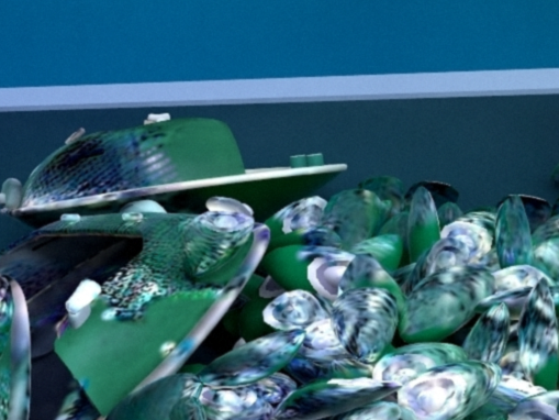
The range from the camera to point [215, 212] is 37.5 centimetres.
From where the picture was taken, point [283, 18] is about 89.2 centimetres away.
In the depth comparison of point [172, 51] and point [98, 6], the closer one is point [172, 51].
Between point [400, 297] and point [399, 382], the greater distance from the camera belongs to point [400, 297].
The distance of point [98, 6] from point [400, 297] is about 69.6 centimetres.
